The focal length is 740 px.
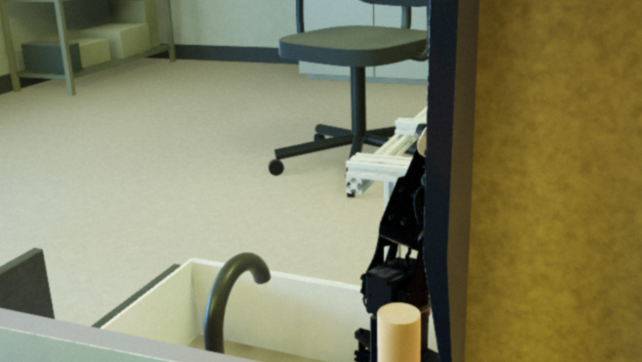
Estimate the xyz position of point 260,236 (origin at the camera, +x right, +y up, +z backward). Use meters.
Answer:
(-0.178, -0.163, -2.187)

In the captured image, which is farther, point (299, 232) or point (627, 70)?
point (299, 232)

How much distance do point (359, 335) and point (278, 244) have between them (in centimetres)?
150.4

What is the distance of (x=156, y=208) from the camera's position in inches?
95.72

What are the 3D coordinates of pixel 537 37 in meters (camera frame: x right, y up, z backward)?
(0.101, 0.067, -0.348)

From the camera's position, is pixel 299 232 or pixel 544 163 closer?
pixel 544 163

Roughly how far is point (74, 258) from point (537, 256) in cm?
189.6

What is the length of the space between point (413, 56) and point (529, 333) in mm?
2124

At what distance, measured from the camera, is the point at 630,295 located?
370mm

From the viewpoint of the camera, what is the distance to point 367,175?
89.4 centimetres

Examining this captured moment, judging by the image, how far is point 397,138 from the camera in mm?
1071

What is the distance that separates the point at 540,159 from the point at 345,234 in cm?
182.1

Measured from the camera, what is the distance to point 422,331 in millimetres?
596

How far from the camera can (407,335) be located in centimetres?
49.3

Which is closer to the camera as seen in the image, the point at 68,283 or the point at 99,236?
the point at 68,283

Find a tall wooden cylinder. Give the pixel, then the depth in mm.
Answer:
(399, 323), 491 mm

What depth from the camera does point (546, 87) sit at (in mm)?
354

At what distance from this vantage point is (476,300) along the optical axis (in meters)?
0.405
